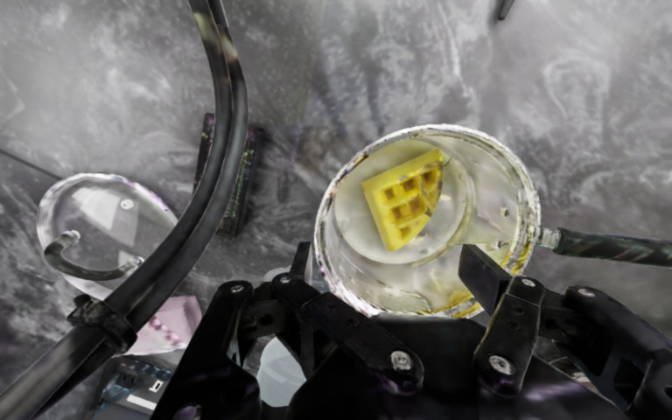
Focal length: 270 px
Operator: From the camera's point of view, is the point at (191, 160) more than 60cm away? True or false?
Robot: False
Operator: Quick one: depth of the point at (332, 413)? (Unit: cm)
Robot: The point at (332, 413) sits about 6.0cm away.
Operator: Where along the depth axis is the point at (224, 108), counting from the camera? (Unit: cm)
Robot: The camera is 8.3cm from the point at (224, 108).
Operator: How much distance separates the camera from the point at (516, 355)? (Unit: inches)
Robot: Close to 2.8in.
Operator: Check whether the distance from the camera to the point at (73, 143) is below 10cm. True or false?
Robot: False
